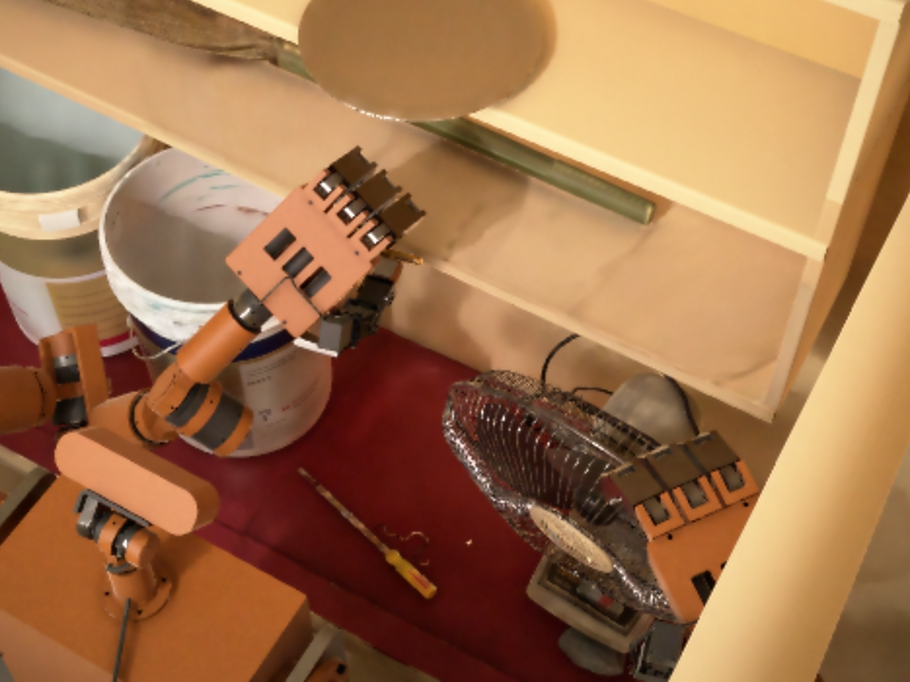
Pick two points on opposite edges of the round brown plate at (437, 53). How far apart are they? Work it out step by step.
Actual size ≈ 25.4 cm
Edges: (298, 37), (541, 37)
Size in the image = 541 - 298 = 243 px
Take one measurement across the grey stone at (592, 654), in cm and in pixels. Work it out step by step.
Actual size ≈ 9.4 cm
Edges: (559, 638), (623, 670)
Size in the image = √((623 - 559)² + (670 - 638)²) = 72 px
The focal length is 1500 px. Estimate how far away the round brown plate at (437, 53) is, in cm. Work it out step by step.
Distance from the camera = focal length × actual size / size in the image = 1500 × 25.4 / 243 = 156.8 cm
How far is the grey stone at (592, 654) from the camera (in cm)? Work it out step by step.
Distance from the camera = focal length × actual size / size in the image = 1500 × 9.4 / 72 = 195.8 cm
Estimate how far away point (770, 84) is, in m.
1.541
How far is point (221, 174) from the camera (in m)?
2.150
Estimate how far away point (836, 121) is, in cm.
150.8
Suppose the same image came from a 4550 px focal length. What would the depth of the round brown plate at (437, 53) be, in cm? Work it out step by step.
Distance from the camera = focal length × actual size / size in the image = 4550 × 25.4 / 243 = 475.6 cm
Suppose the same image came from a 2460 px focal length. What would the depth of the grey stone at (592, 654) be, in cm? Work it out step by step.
Distance from the camera = focal length × actual size / size in the image = 2460 × 9.4 / 72 = 321.2 cm
